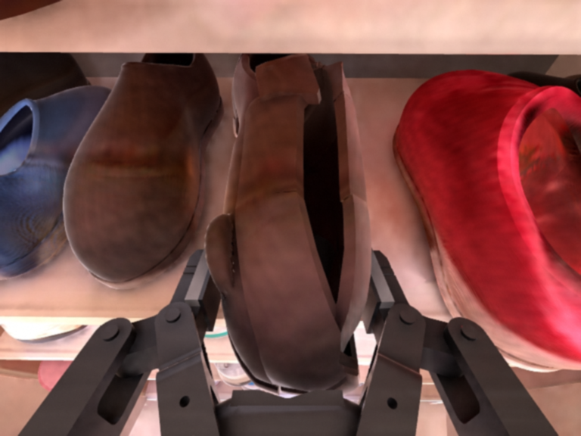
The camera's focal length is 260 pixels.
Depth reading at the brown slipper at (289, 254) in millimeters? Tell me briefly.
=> Maybe 92 millimetres.
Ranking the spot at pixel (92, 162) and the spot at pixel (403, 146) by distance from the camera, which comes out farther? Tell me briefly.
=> The farther one is the spot at pixel (403, 146).
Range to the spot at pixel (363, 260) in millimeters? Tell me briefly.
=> Somewhere near 94 millimetres.
